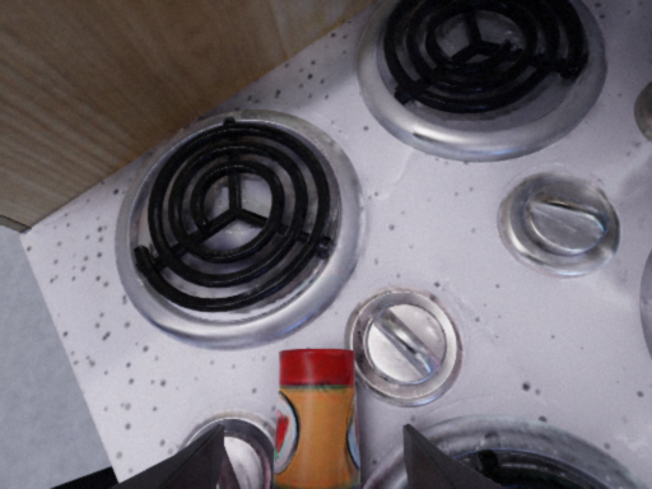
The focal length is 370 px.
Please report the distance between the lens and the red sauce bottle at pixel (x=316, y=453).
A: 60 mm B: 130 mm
B

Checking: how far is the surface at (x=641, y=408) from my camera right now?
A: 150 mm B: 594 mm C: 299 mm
A

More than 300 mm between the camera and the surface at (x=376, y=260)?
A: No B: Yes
A

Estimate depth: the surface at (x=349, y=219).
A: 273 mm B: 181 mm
B

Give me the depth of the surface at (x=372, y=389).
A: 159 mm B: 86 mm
A

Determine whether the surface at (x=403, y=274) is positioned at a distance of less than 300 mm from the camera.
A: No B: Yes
B

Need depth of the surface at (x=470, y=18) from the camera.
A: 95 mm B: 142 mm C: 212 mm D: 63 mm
C

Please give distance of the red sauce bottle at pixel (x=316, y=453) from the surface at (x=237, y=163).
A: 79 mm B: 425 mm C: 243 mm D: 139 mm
D

